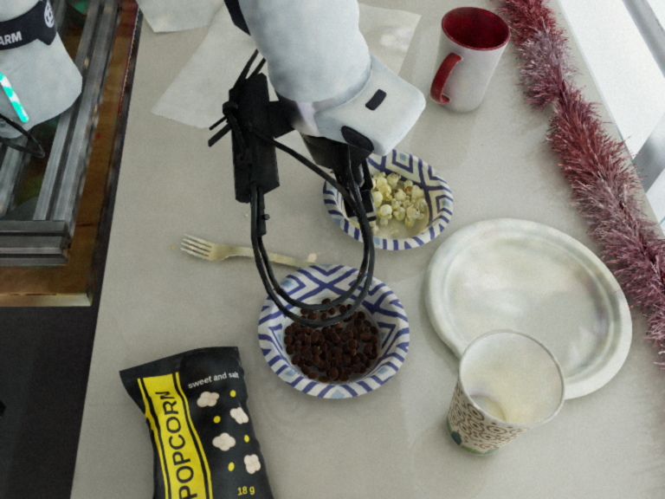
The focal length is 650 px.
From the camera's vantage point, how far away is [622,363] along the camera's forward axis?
665mm

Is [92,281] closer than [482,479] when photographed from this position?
No

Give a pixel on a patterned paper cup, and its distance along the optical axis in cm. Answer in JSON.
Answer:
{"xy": [517, 391], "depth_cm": 60.6}

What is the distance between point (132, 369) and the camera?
57.4 centimetres

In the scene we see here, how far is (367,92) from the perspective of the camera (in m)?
0.55

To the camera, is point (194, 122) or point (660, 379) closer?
point (660, 379)

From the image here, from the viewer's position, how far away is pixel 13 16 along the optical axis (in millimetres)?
736

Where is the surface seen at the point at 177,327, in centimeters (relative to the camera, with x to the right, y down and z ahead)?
(-15.9, 7.9, 66.5)

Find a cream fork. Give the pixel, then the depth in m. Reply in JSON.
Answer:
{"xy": [216, 251], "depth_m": 0.721}

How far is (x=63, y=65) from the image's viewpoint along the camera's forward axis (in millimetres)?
835

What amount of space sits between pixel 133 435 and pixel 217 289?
0.562ft

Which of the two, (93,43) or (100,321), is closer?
(100,321)

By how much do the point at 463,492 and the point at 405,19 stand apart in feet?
2.31

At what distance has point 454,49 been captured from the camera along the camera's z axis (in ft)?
2.66

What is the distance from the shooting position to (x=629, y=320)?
2.277 ft

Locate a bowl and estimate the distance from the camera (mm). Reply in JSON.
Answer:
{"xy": [390, 331], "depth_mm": 658}

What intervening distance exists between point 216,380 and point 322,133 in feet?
0.79

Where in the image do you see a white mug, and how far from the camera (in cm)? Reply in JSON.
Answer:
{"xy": [454, 80], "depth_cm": 84.7}

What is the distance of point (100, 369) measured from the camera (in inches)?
24.88

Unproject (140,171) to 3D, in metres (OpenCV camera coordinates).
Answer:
(-0.230, -0.094, 0.781)

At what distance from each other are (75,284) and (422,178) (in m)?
0.43
